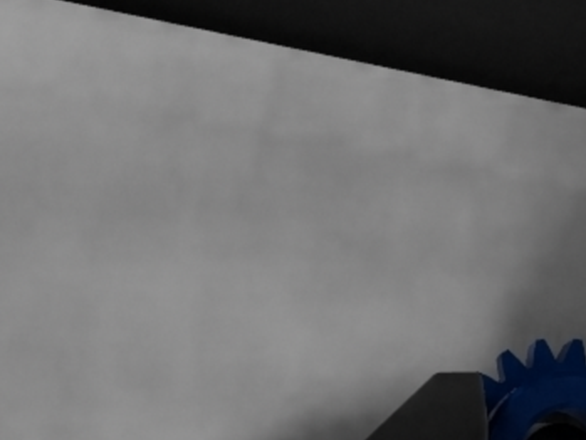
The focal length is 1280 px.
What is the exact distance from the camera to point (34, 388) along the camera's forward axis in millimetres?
142

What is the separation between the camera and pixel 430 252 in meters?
0.139

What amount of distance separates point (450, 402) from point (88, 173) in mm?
61

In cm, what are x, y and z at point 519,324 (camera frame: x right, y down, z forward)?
(2.5, 1.1, 13.7)

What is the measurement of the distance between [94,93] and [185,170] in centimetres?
1.4

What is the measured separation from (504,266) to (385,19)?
34mm

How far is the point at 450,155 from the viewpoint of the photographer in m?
0.141

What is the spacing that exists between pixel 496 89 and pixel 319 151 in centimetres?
2.3

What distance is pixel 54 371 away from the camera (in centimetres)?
14.2

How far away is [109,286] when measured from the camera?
0.468ft

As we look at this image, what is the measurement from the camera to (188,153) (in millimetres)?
144

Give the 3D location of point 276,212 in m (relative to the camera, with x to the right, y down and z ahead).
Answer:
(-0.002, -0.001, 0.142)

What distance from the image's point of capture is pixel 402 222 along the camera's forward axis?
14.0 cm

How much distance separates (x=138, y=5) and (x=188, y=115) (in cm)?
1.8

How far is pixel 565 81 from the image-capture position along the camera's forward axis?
14.7 centimetres

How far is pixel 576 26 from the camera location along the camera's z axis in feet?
0.485

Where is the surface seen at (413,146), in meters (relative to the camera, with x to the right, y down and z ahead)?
(0.013, -0.008, 0.141)
